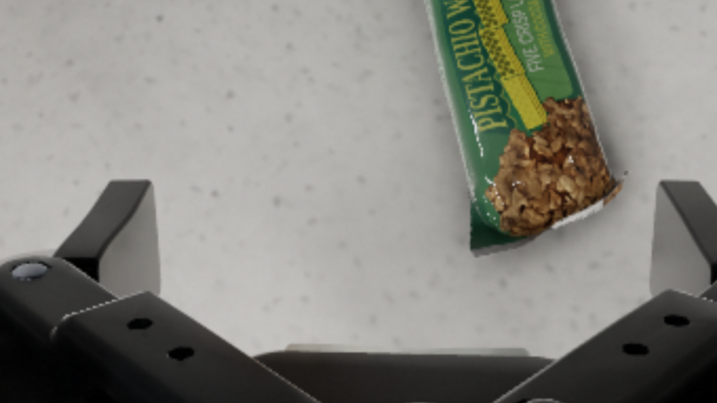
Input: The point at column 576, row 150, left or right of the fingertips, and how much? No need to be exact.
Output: right 2 inches
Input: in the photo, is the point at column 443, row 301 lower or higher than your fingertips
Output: lower
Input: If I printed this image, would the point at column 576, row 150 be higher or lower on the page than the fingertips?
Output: higher
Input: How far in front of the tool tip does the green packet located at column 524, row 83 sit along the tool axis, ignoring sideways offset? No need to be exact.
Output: approx. 6 inches
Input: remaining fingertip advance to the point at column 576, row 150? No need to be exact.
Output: approx. 5 inches
